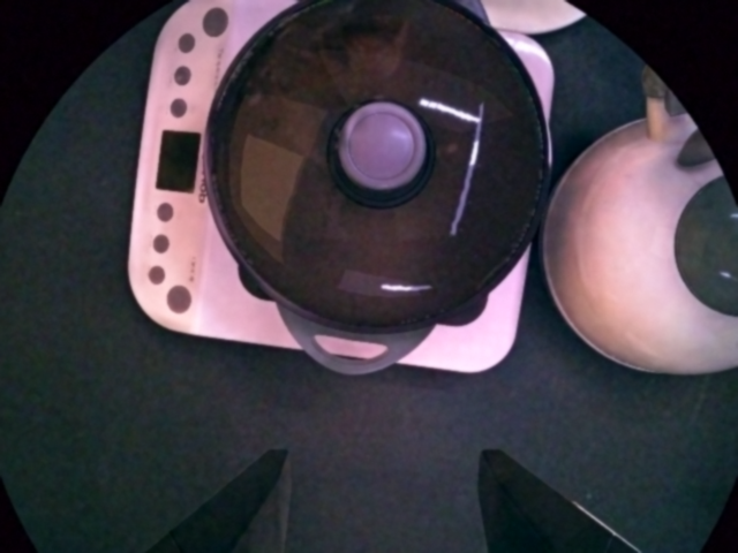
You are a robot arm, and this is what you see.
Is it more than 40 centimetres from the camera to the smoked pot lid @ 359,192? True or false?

false

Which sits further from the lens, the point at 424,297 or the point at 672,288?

the point at 672,288

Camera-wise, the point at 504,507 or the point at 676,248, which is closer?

the point at 504,507

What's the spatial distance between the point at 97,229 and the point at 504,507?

approximately 26.2 centimetres

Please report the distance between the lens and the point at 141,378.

approximately 30.0 centimetres

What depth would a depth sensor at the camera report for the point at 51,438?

approximately 30.1 centimetres

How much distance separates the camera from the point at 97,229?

approximately 29.6 centimetres

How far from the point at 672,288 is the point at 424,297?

approximately 10.8 centimetres

